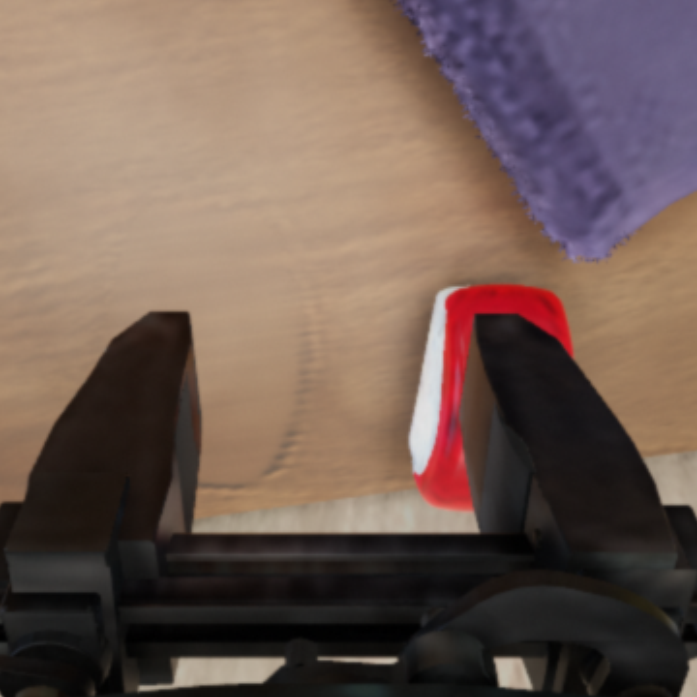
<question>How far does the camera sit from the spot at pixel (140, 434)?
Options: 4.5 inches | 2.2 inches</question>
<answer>4.5 inches</answer>
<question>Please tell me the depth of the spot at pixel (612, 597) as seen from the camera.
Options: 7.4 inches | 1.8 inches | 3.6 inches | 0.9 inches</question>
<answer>3.6 inches</answer>
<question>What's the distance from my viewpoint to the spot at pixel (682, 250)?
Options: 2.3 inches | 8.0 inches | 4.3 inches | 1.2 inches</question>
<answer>8.0 inches</answer>
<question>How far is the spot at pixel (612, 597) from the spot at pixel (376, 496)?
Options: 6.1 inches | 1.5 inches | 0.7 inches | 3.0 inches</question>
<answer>6.1 inches</answer>
